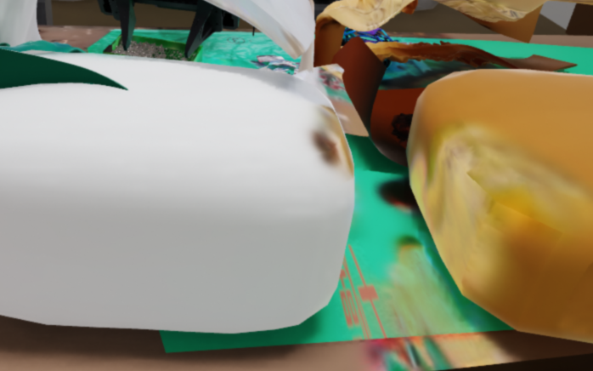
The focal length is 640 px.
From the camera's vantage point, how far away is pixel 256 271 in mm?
482

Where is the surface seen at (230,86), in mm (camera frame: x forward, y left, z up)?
(520, 54, 81)

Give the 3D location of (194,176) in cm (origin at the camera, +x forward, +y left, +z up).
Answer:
(43.7, 7.1, 0.6)

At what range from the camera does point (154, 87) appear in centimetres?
50.1

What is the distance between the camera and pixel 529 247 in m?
0.522

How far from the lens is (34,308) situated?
19.22 inches

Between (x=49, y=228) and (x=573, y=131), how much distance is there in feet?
1.557

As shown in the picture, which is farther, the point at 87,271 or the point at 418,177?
the point at 418,177

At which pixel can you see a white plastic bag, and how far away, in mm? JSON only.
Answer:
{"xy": [247, 158], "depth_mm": 447}

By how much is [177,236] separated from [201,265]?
0.107 feet

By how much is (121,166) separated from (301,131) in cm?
13.6

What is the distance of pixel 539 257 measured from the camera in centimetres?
51.9

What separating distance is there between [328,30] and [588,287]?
48.5 cm

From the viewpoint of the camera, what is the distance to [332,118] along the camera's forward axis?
527 mm

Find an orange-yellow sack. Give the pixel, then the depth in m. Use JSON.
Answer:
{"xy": [570, 179], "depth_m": 0.546}

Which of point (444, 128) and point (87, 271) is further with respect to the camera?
point (444, 128)

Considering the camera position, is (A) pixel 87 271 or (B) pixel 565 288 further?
(B) pixel 565 288

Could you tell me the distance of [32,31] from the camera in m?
0.847

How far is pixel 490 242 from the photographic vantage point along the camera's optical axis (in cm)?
54.6
